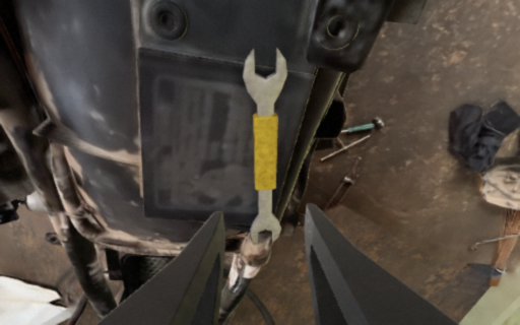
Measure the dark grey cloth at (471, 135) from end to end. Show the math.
Actual size ≈ 22.6 cm
Endpoints: (452, 111), (493, 161)
Size in pixels = √((493 − 452)² + (161 − 111)²) = 65 px
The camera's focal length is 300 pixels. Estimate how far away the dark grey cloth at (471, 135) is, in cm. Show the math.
Distance = focal length × actual size ÷ size in pixels = 300 × 22.6 ÷ 65 = 104.3 cm
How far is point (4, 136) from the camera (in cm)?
20.1
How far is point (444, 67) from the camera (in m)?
0.91
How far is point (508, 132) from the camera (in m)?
1.02
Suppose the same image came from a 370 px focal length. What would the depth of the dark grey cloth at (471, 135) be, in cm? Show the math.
Distance = focal length × actual size ÷ size in pixels = 370 × 22.6 ÷ 65 = 128.6 cm
